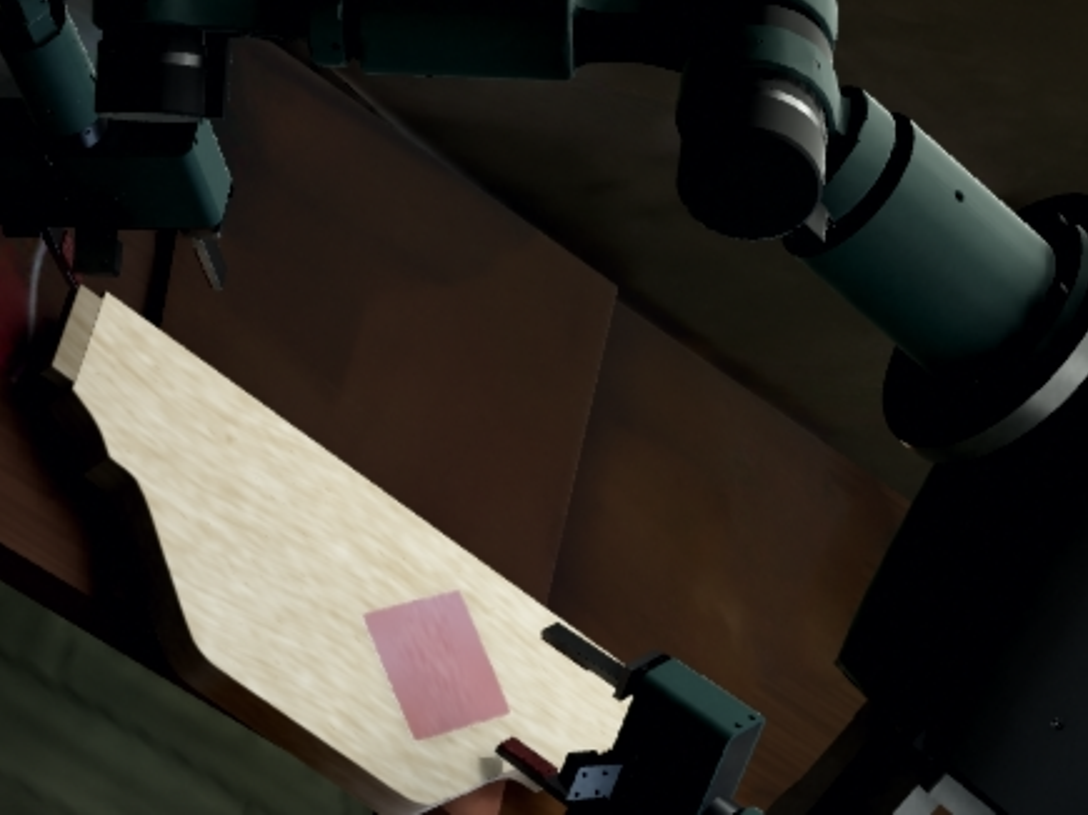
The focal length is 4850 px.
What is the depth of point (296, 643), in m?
3.130
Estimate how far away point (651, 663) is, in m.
3.114
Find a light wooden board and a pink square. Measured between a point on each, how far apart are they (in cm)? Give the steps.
Light wooden board: pixel (248, 616), depth ≈ 311.2 cm
Pink square: pixel (448, 693), depth ≈ 320.1 cm
Offset in the image plane ≈ 13.9 cm
Depth offset = 320.1 - 311.2 = 8.9 cm
Total distance = sqrt(offset in the image plane^2 + depth offset^2) = sqrt(13.9^2 + 8.9^2) = 16.5 cm
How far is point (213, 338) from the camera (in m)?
3.243
